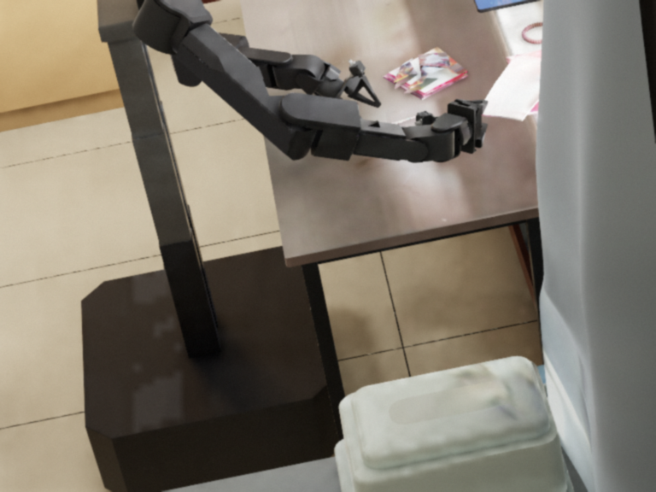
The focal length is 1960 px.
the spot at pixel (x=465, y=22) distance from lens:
482cm.
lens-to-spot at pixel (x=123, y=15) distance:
421cm.
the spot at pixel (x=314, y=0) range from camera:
502cm.
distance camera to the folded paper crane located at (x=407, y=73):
465cm.
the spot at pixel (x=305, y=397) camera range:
460cm.
